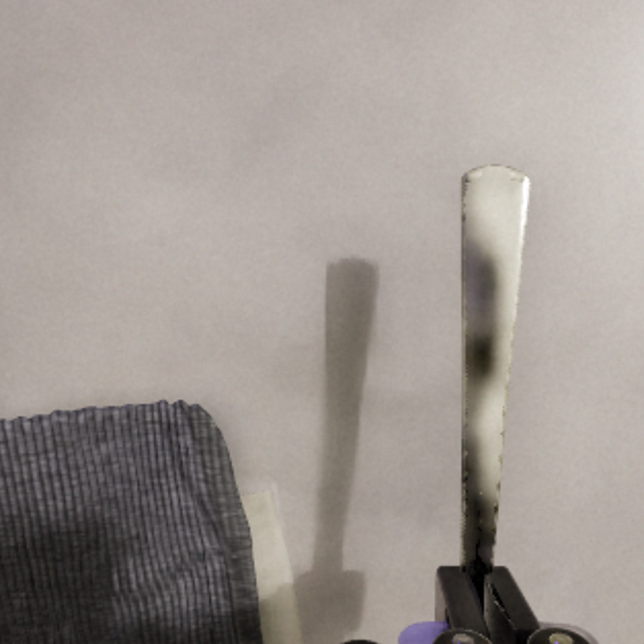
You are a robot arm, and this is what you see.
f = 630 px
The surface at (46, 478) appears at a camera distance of 20.8 centimetres.
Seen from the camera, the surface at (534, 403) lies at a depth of 20.2 centimetres.
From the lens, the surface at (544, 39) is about 19.9 centimetres away.
